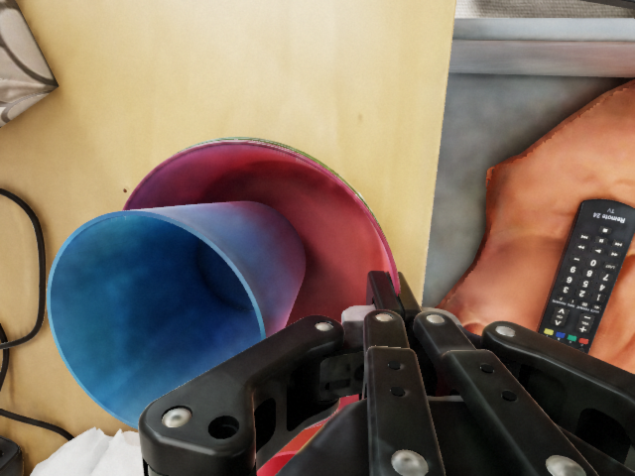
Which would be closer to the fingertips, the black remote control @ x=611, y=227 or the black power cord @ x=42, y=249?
The black power cord.

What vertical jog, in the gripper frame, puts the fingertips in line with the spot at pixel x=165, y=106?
Up: 7.2cm.

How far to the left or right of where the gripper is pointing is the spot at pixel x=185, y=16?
Left: 10.1cm.

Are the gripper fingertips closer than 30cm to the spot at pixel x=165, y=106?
Yes.

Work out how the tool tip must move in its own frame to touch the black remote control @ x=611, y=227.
Right: 24.7cm / down: 3.5cm / forward: 21.2cm.

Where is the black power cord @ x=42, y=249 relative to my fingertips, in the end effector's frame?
Left: 22.1cm / down: 2.5cm / forward: 12.5cm.

